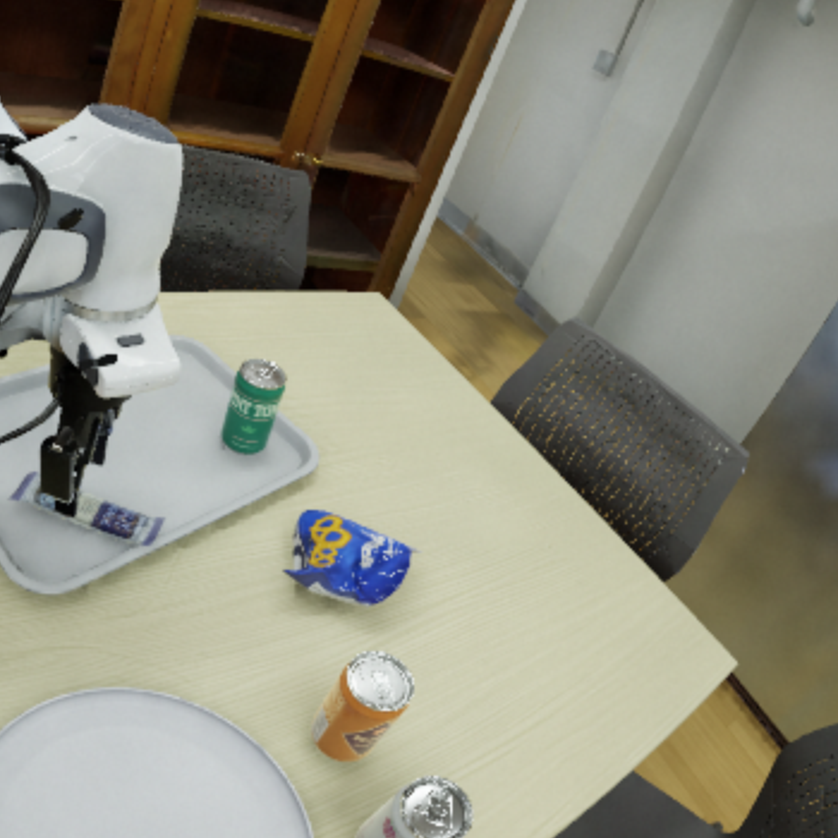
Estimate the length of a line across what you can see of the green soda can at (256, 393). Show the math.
Real size ≈ 11.4 cm
Edges: (238, 454), (266, 361)
Apparent size = √((266 - 238)² + (454 - 361)²) = 97 px
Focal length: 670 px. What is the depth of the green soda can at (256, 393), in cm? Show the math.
Distance = focal length · real size / apparent size = 670 · 11.4 / 97 = 78.7 cm
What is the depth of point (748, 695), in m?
1.595
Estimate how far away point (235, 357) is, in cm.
94.0
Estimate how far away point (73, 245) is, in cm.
37.9
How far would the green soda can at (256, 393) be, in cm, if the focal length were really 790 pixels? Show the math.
Distance = focal length · real size / apparent size = 790 · 11.4 / 97 = 92.8 cm
